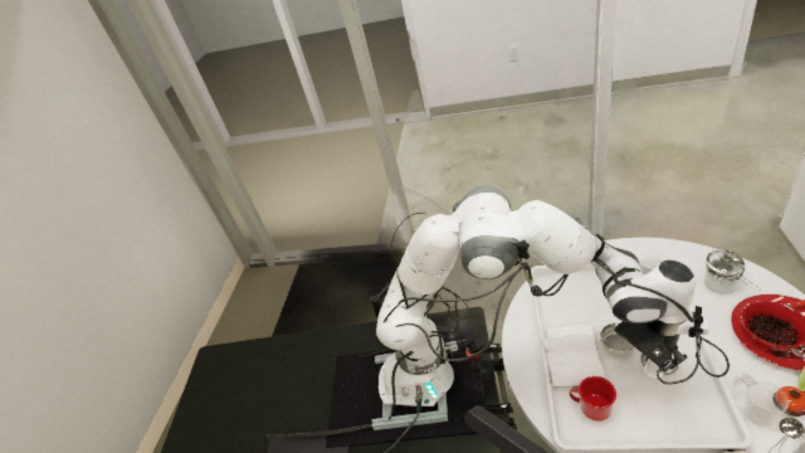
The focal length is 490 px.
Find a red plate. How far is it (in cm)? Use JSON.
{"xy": [757, 350], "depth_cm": 133.4}
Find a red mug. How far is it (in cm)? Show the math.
Pixel: (601, 390)
Edges: (581, 410), (613, 385)
Size in the image = sqrt((613 - 581)^2 + (410 - 385)^2) = 41 px
Real size: about 10.6 cm
Distance = focal length * real size / size in the image = 490 * 10.6 / 41 = 126.7 cm
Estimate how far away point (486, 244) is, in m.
0.93
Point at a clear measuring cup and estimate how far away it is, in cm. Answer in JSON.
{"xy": [759, 394], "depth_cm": 122.9}
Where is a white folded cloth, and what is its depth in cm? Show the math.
Pixel: (562, 352)
Edges: (548, 360), (597, 348)
Size in the image = sqrt((597 - 548)^2 + (360 - 348)^2) = 50 px
Real size: about 14.7 cm
Distance = focal length * real size / size in the image = 490 * 14.7 / 50 = 144.1 cm
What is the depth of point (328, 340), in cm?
168.8
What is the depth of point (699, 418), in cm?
124.6
